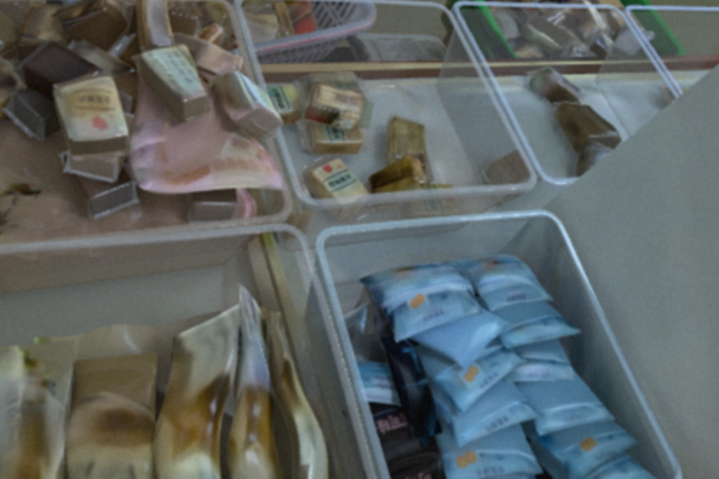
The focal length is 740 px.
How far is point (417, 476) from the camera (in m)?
0.64
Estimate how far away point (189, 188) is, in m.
0.66
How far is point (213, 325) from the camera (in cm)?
64.7
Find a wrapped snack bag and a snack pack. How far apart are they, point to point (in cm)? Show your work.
Wrapped snack bag: at (90, 444), depth ~ 58.1 cm
Snack pack: at (106, 131), depth ~ 64.2 cm
Gap across the image ~ 24.5 cm
Depth gap = 64.2 - 58.1 = 6.1 cm
Total distance = sqrt(gap across the image**2 + depth gap**2) = sqrt(24.5**2 + 6.1**2) = 25.2 cm
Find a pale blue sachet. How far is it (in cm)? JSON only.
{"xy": [568, 455], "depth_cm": 68.3}
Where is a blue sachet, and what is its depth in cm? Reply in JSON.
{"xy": [428, 297], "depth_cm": 75.9}
